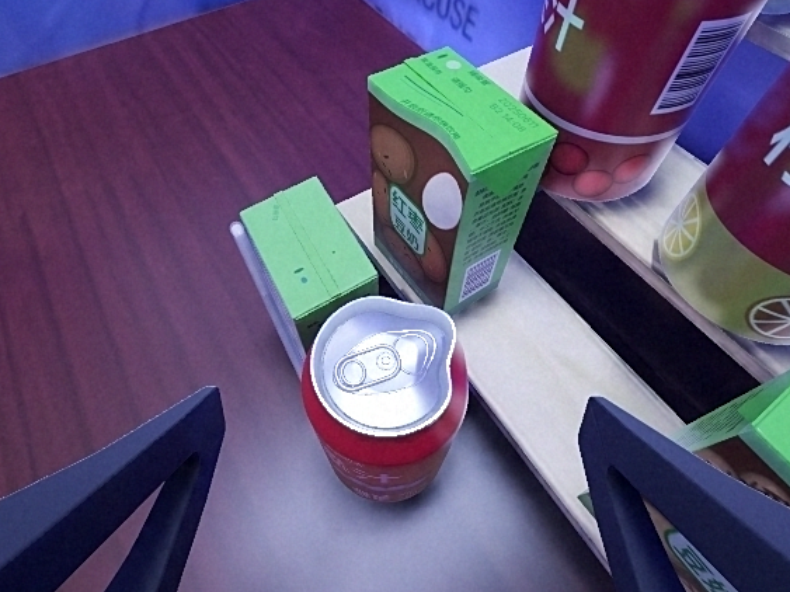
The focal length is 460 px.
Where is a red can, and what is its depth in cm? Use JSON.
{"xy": [362, 393], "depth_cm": 16.2}
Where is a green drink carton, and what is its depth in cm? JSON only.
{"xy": [432, 159], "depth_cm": 17.2}
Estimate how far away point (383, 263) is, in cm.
25.9
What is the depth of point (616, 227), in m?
0.199
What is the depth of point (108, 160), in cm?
39.0
